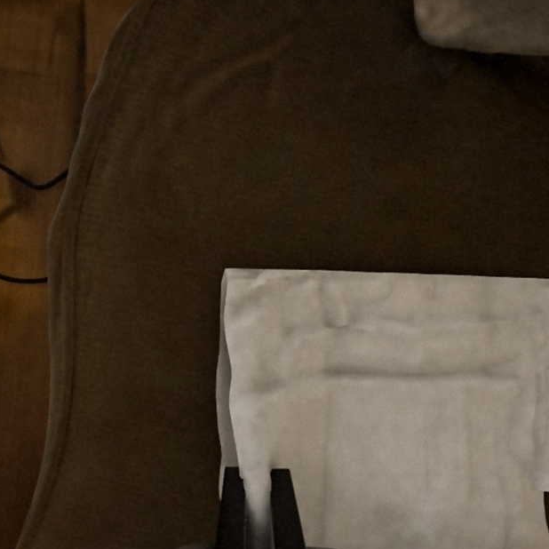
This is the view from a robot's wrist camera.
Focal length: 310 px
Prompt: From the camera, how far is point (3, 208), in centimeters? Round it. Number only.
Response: 61

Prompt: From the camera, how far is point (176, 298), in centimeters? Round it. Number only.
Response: 15

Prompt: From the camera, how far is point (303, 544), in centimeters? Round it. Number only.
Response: 8

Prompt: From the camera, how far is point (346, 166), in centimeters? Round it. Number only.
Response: 17

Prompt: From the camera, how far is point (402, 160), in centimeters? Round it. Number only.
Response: 18

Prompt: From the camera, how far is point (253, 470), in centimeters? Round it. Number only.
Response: 10

